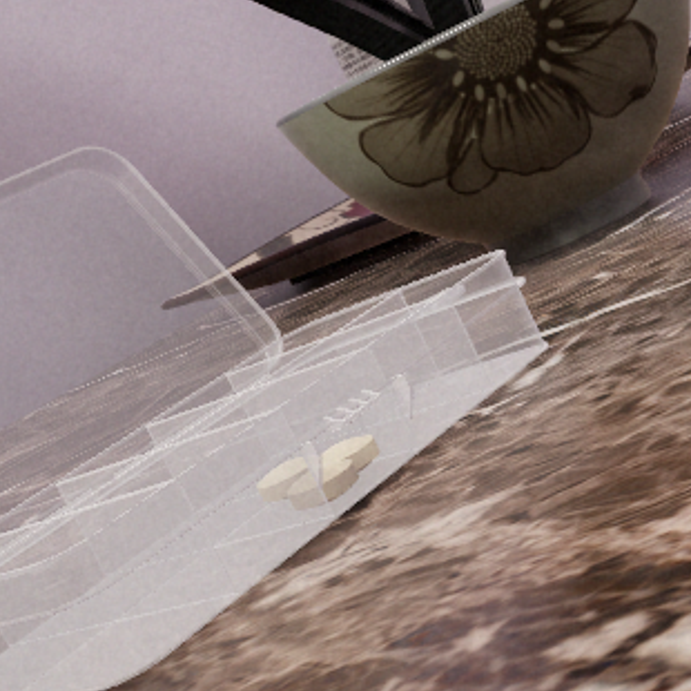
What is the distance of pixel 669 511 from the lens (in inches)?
7.43

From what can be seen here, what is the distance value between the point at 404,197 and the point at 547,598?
25.5cm

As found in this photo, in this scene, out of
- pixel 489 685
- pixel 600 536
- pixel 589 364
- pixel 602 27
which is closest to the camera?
pixel 489 685

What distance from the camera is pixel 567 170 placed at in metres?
0.417

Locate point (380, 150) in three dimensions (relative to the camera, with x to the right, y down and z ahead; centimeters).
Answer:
(0.9, -4.9, 41.5)

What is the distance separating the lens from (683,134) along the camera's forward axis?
563mm

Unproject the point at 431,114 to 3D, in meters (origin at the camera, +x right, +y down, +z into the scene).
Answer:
(0.021, -0.056, 0.403)

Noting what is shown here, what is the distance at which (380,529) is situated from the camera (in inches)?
9.63

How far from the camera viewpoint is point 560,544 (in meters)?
0.196

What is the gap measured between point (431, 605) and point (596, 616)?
34 mm

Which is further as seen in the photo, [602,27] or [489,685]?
[602,27]

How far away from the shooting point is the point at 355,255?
2.274 ft

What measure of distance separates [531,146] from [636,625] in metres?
0.259

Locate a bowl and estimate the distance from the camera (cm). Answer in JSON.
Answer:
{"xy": [591, 50], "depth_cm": 40.0}

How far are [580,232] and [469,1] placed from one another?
0.076m

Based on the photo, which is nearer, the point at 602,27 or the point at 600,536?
the point at 600,536

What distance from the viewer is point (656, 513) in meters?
0.190

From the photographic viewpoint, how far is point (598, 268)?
1.241ft
